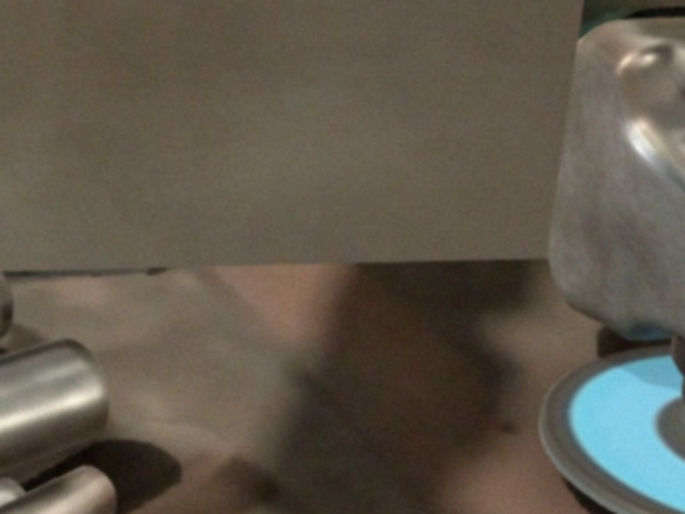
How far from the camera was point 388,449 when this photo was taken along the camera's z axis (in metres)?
0.43

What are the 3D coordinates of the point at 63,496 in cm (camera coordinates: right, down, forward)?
(-5.3, 4.5, 36.3)

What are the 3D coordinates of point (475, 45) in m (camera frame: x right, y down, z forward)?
(0.013, -0.021, 0.192)

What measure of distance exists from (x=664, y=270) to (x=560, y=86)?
225 mm

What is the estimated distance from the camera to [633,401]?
445mm

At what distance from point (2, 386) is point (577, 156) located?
0.14 metres

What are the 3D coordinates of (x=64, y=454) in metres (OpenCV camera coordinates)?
(-0.061, 0.043, 0.420)

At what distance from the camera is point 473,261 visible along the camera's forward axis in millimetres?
512

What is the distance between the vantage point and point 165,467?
420 mm

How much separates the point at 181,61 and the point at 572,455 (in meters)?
0.24

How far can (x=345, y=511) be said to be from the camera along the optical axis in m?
0.41

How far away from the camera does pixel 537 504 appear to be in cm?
42.3

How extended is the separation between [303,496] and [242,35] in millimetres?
239

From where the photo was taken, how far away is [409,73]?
0.19 metres

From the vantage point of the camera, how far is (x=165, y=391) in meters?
0.44

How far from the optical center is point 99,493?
36.9cm
